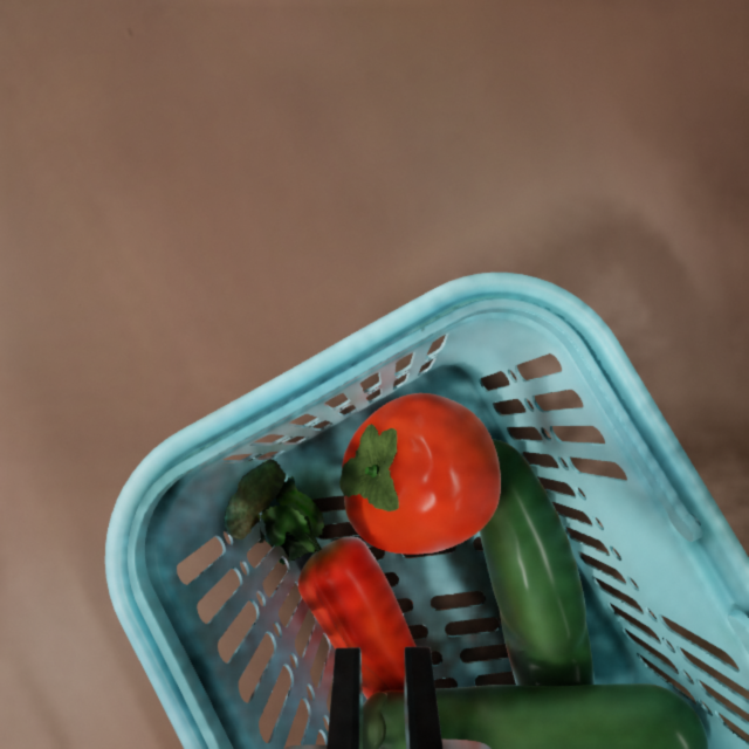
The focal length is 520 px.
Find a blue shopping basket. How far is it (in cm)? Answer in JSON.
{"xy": [194, 679], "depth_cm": 18.1}
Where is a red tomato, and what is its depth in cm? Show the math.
Location: (434, 455)
Endpoints: (420, 393), (420, 553)
Size in pixels = 553 − 393 = 160 px
Actual size ≈ 7.9 cm
Depth = focal length × actual size ÷ size in pixels = 520 × 7.9 ÷ 160 = 25.7 cm
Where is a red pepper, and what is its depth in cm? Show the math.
Location: (338, 583)
Endpoints: (303, 600), (367, 546)
Size in pixels = √((367 − 303)² + (600 − 546)²) = 84 px
Actual size ≈ 4.6 cm
Depth = focal length × actual size ÷ size in pixels = 520 × 4.6 ÷ 84 = 28.5 cm
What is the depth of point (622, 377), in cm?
18.4
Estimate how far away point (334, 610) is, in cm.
28.2
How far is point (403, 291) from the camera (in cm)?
34.1
